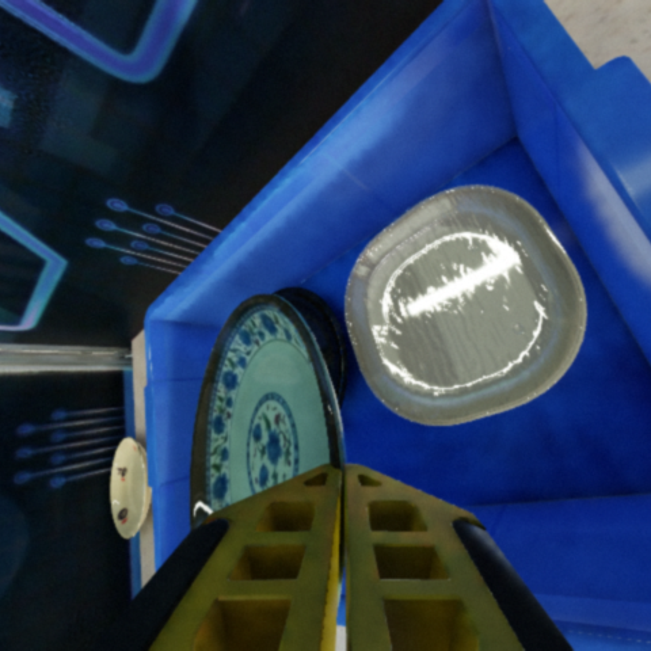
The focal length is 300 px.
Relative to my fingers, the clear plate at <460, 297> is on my right.
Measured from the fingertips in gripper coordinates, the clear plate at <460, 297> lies 7.5 cm to the right, 2.2 cm up and 12.6 cm forward.
